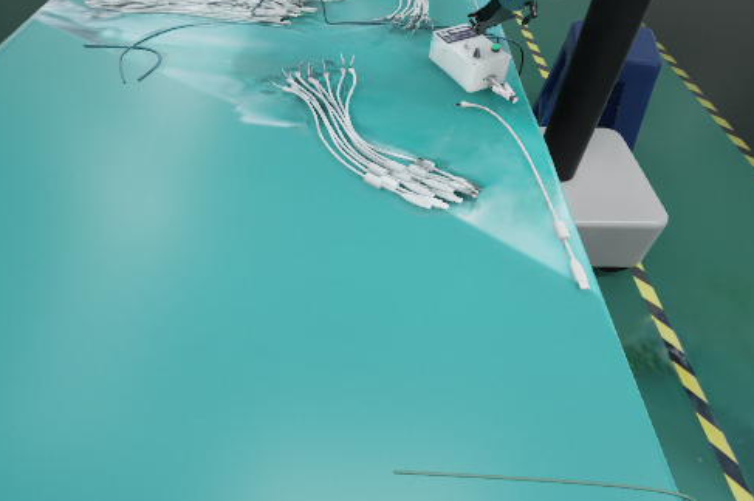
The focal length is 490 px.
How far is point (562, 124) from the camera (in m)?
1.38
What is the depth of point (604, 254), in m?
1.49
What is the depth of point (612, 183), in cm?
151.4
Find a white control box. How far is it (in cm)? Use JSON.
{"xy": [469, 70], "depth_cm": 95.7}
